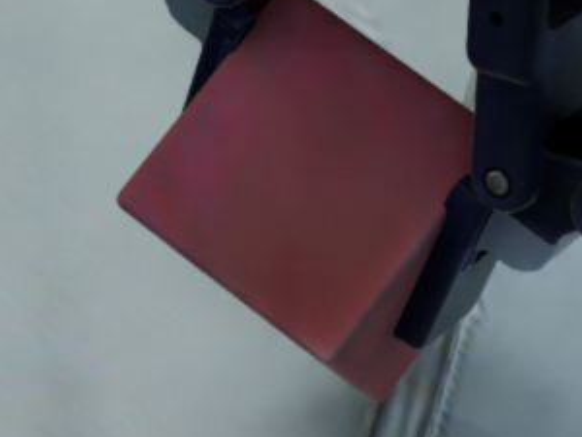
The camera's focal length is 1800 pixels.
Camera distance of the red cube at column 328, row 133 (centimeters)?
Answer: 31.3
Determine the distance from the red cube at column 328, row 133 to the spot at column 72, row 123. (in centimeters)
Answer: 14.5
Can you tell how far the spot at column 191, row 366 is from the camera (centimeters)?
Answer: 39.4
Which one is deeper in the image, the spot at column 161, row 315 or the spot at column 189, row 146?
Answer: spot at column 161, row 315
